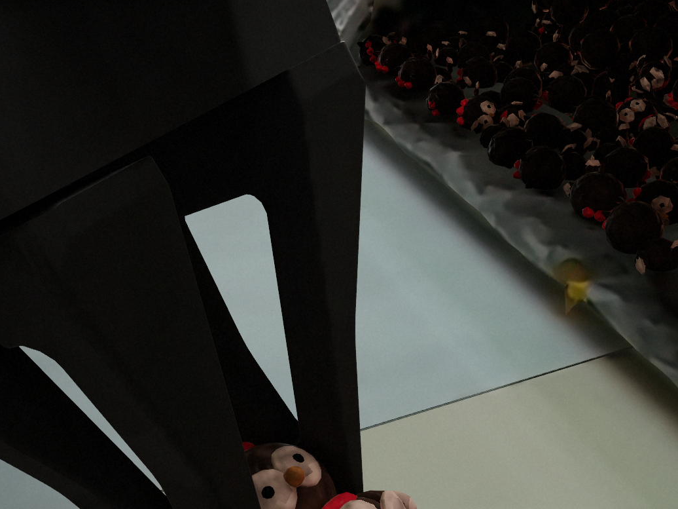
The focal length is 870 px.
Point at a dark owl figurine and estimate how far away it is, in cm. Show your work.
Location: (555, 170)
Edges: (548, 146), (551, 189)
Size in pixels = √((551 - 548)² + (189 - 146)²) = 43 px
Real size ≈ 2.0 cm
Depth = focal length × real size / size in pixels = 870 × 2.0 / 43 = 40.5 cm
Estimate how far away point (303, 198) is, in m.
0.132
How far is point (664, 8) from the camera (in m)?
0.528
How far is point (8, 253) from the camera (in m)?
0.090
